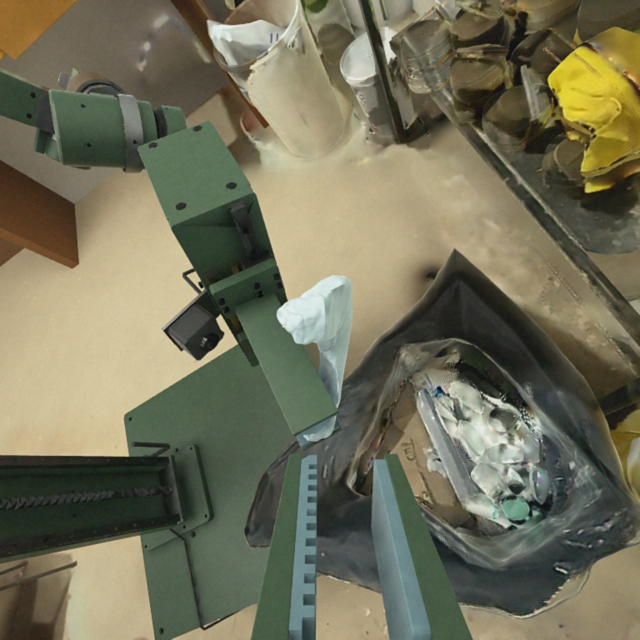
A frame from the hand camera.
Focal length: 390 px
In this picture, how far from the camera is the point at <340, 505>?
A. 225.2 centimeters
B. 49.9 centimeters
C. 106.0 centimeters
B. 49.9 centimeters
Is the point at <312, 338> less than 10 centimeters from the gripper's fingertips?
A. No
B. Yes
B. Yes
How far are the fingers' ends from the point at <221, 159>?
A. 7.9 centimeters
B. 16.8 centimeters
B. 16.8 centimeters
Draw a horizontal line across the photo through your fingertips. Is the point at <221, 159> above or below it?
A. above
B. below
A. above
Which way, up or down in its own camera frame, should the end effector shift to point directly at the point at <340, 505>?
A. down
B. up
A. down
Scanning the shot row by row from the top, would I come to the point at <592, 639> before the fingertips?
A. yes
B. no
B. no
